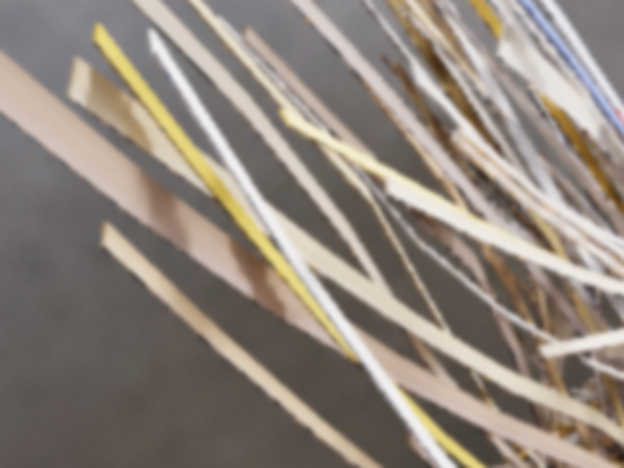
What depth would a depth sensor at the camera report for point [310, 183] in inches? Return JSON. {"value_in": 36.7}
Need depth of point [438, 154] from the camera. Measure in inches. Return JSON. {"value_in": 39.4}
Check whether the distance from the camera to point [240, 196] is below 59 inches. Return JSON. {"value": true}
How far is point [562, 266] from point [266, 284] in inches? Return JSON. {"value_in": 2.7}
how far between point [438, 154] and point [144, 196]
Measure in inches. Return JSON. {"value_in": 6.6}
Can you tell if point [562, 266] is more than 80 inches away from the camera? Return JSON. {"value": false}
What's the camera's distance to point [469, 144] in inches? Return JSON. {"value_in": 36.1}
